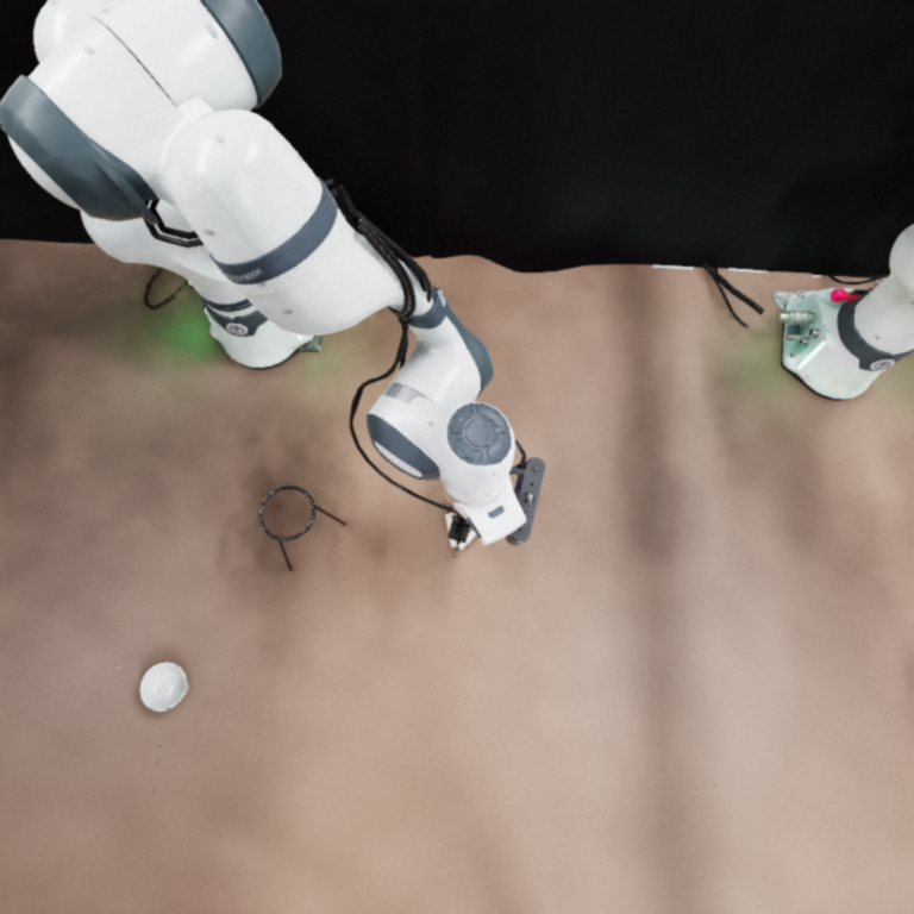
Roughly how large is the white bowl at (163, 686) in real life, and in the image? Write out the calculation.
Actual size ~ 6.5 cm
Opposite edges: (147, 671), (178, 702)
Size in the image = sqrt((178 - 147)**2 + (702 - 671)**2) = 44 px
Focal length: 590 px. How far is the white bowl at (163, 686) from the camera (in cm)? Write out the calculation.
Distance = focal length * actual size / size in the image = 590 * 6.5 / 44 = 87.2 cm
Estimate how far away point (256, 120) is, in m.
0.431
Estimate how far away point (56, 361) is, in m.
1.067
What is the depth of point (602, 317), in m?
1.129
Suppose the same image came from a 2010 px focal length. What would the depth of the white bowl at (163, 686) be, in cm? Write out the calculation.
Distance = focal length * actual size / size in the image = 2010 * 6.5 / 44 = 296.9 cm
